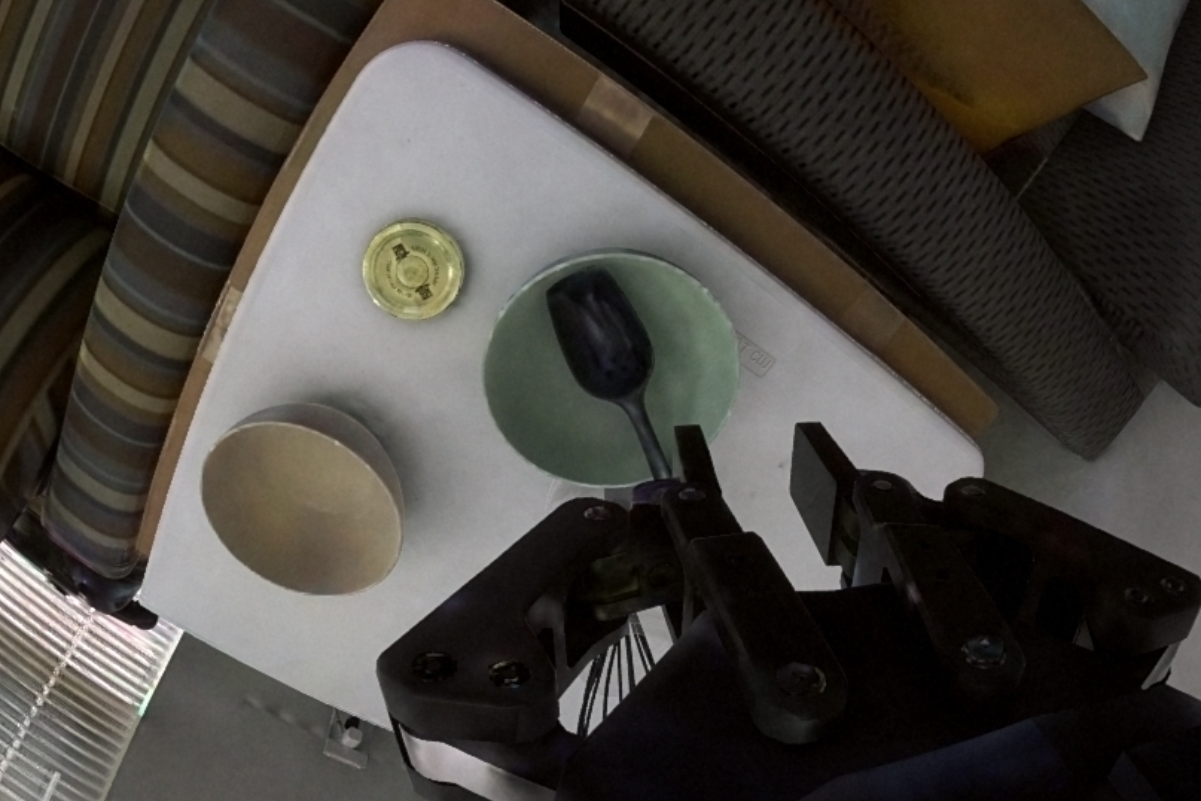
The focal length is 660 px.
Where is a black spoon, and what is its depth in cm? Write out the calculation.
Pixel: (584, 326)
Opposite edges: (587, 392), (654, 359)
Span in the image = sqrt((654 - 587)**2 + (392 - 359)**2) = 75 px
True span ~ 4.7 cm
Depth = focal length * true span / span in the image = 660 * 4.7 / 75 = 41.4 cm
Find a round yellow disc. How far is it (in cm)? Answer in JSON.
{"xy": [426, 267], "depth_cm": 40.0}
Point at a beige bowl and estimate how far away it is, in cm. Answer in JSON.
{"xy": [313, 506], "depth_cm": 46.7}
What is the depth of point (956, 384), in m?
0.53
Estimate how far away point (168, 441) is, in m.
0.48
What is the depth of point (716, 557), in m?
0.10
